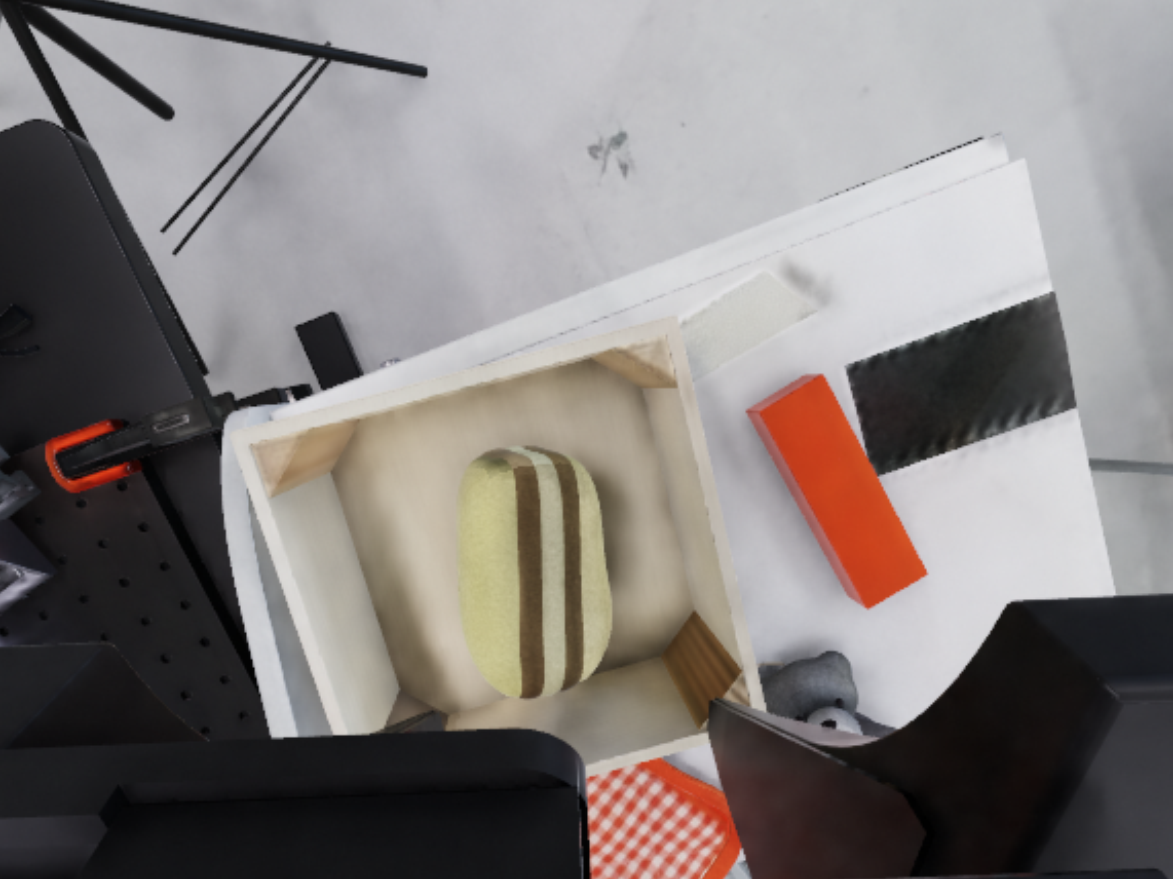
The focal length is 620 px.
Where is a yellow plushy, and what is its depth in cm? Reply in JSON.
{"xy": [528, 524], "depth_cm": 19.1}
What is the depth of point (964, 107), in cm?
101.8
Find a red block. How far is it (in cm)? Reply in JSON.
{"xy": [804, 432], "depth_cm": 23.0}
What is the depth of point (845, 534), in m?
0.237
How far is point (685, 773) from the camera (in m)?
0.260
